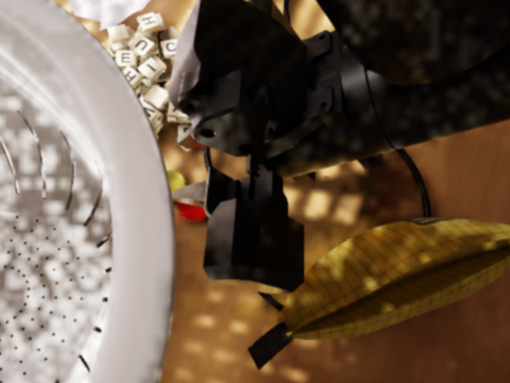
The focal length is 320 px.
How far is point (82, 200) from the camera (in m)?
0.23
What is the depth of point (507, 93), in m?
0.12
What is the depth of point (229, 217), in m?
0.16
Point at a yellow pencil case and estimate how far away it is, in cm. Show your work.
Pixel: (435, 248)
Endpoints: (373, 228), (407, 319)
Apparent span = sqrt((407 - 373)^2 + (319 - 228)^2) = 97 px
Real span ≈ 7.7 cm
Depth = focal length * real span / apparent span = 320 * 7.7 / 97 = 25.4 cm
